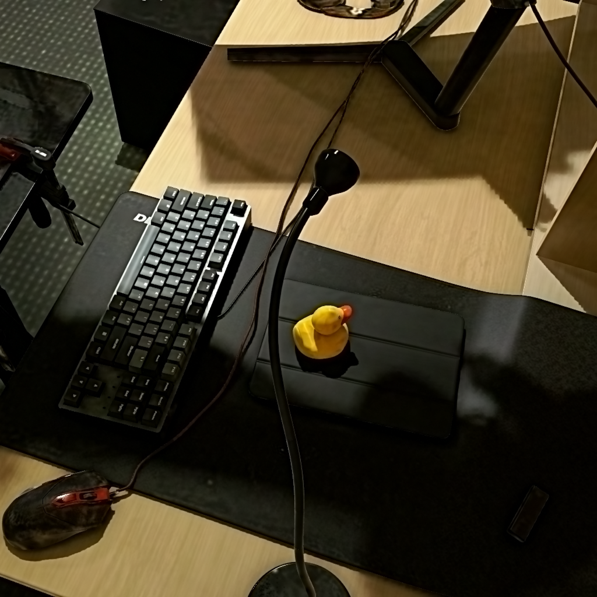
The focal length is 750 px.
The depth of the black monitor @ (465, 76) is 1.08 m.
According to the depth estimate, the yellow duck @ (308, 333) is 0.93 m from the camera.
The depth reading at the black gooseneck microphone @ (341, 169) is 0.51 m.
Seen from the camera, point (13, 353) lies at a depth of 1.48 m.
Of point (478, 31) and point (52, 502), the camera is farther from point (478, 31).
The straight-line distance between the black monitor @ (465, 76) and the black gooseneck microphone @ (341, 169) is 0.64 m.
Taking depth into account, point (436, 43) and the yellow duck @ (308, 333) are 0.65 m apart.
